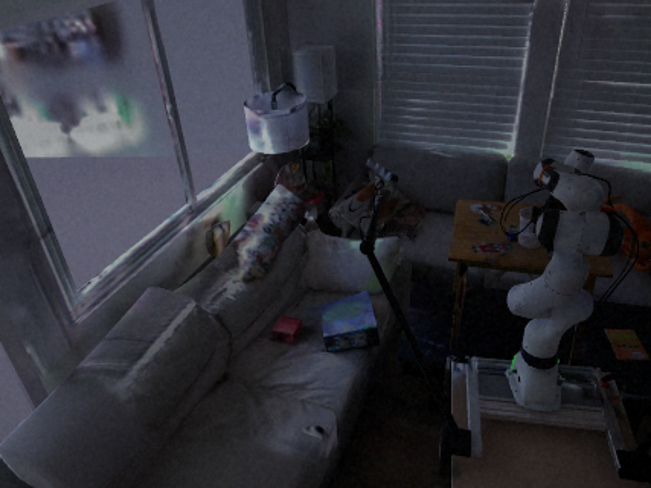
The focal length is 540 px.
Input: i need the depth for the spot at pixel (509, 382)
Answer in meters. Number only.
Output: 1.9
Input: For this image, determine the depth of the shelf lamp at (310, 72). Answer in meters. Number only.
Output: 3.4
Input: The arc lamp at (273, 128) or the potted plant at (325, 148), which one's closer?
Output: arc lamp
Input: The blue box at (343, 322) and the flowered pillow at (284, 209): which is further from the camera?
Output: flowered pillow
